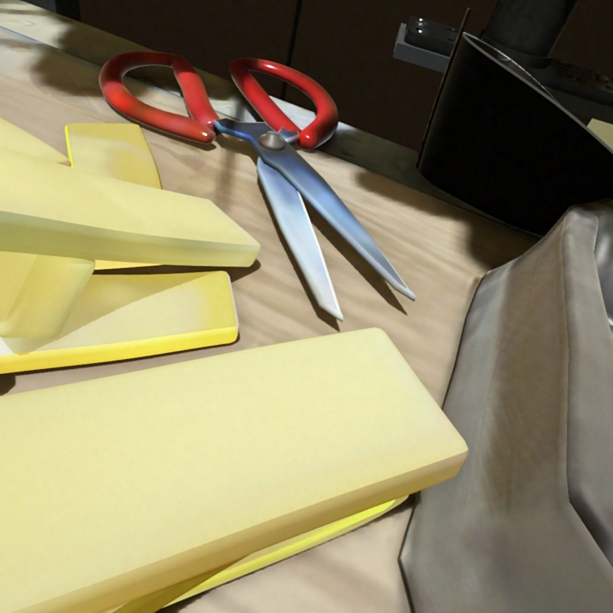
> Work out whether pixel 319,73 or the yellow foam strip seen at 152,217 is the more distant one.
Pixel 319,73.
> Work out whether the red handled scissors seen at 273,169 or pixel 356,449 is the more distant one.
The red handled scissors seen at 273,169.
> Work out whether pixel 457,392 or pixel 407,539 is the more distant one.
Pixel 457,392.
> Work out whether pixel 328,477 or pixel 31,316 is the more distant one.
Pixel 31,316.
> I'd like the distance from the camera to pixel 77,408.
Roughly 7.0 centimetres.
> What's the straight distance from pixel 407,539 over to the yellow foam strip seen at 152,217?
Roughly 10.2 centimetres.
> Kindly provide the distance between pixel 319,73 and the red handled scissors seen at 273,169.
Roughly 113.3 centimetres.
